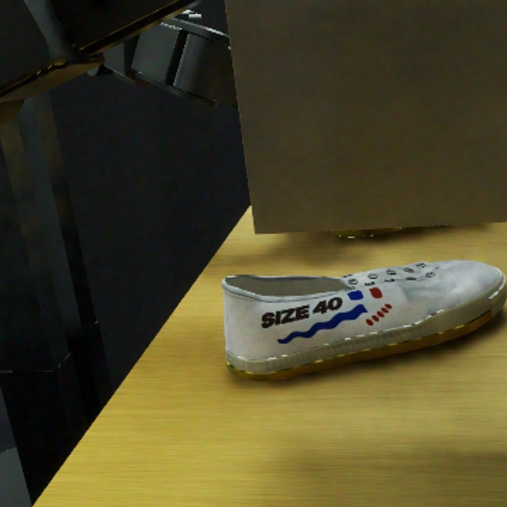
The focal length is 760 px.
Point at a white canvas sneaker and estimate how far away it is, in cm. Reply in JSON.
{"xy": [272, 344], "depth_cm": 57.9}
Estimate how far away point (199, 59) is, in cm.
78.5
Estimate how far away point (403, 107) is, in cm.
46.0
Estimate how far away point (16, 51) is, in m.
0.591
